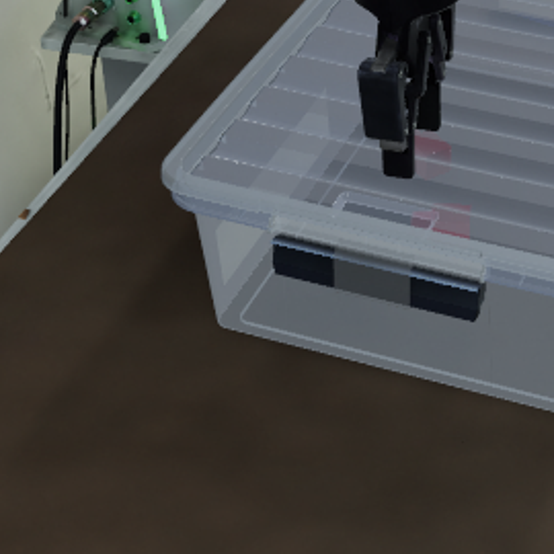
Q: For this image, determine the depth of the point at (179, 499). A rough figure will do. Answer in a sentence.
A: It's 1.3 m away.
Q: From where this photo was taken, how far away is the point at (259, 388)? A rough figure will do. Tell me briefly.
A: Around 1.4 m.
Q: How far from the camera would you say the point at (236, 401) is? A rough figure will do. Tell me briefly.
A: About 1.4 m.
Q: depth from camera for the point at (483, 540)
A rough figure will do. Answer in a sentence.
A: Its depth is about 1.2 m.
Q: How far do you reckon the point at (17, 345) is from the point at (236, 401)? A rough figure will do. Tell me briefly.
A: Estimated: 0.2 m.
